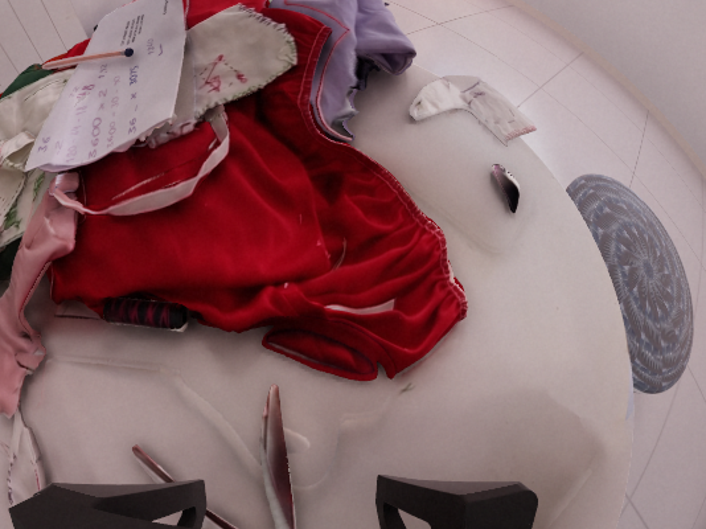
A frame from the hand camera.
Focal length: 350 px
<question>you need to point at the lilac cloth @ (365, 48) - up or down in your camera picture?</question>
<answer>up</answer>
<question>Compute the left/right, up/down and forward/back components of the move to pixel (81, 131), in the hand frame. In mm, please.</question>
<answer>142 millimetres to the left, then 194 millimetres up, then 40 millimetres forward</answer>
<question>For the fingers to point straight at the red cloth @ (351, 259), how much horizontal and vertical travel is needed? In mm, please.</question>
<answer>33 millimetres to the right, then 107 millimetres up</answer>
<question>In this wrist-cam shot, is the white paper sheet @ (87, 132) on the left or the right side of the fingers?</question>
<answer>left</answer>
<question>Gripper-to-pink cloth strip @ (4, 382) alignment offset, please. In mm, please.</question>
<answer>213 millimetres to the left, then 24 millimetres up</answer>
<question>If the end effector travels 90 millimetres straight along where it's pointed, does it stop short of the white paper sheet?</question>
<answer>no</answer>
<question>From the end effector's own viewpoint, up or down to point at the white paper sheet?</question>
<answer>up</answer>
<question>What is the two-direction offset between the gripper axis and pixel (407, 322)? In mm, please.</question>
<answer>62 millimetres to the right, then 71 millimetres up</answer>
